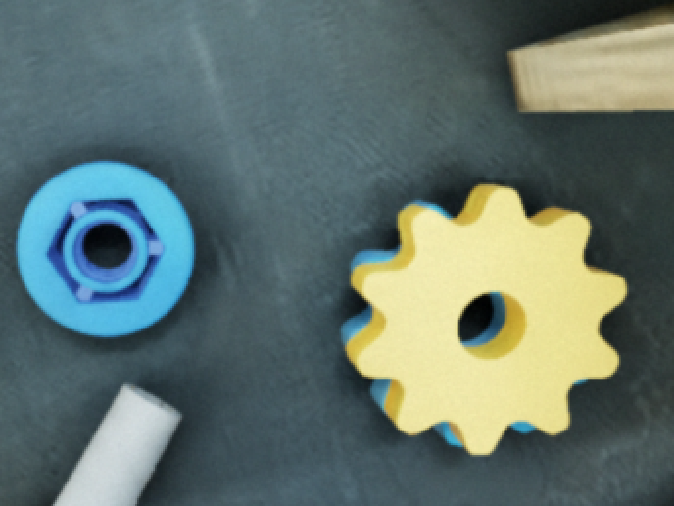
distance from the yellow gear seen at 469,381 to the blue round nut seen at 149,267 - 0.067 meters
the surface at 151,110 distance from the surface at 586,185 - 0.094 meters
farther-by the surface at 663,467 vs the surface at 136,308 - 0.049 meters
